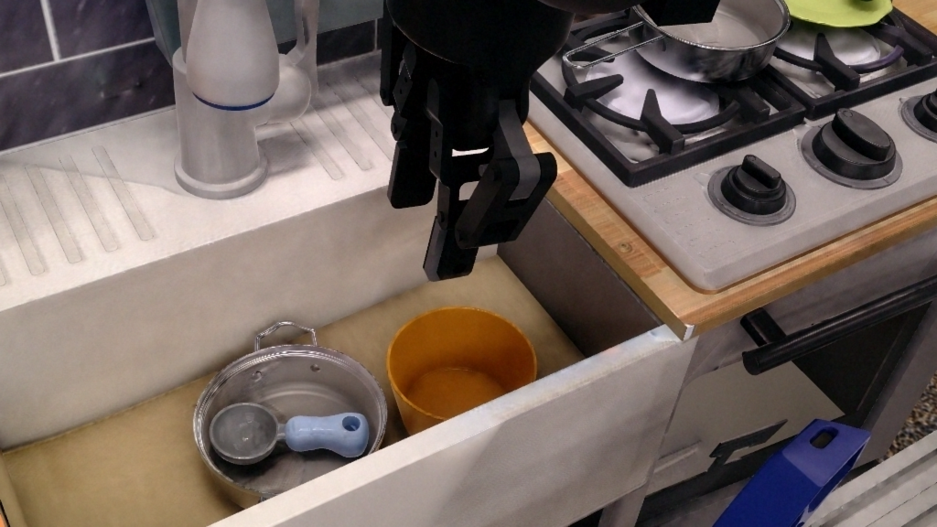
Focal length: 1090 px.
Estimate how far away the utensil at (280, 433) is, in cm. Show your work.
Real size ≈ 8.4 cm
Endpoints: (209, 433), (368, 433)
Size in the image = 368 - 209 = 159 px
Distance from the camera = focal length * real size / size in the image = 1090 * 8.4 / 159 = 57.6 cm
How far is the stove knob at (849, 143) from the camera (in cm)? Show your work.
Real size ≈ 4.7 cm
Endpoints: (823, 126), (891, 171)
Size in the image = sqrt((891 - 823)^2 + (171 - 126)^2) = 82 px
Distance from the camera = focal length * real size / size in the image = 1090 * 4.7 / 82 = 62.5 cm
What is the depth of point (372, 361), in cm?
63.8
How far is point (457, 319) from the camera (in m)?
0.614
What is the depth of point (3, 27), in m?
0.550
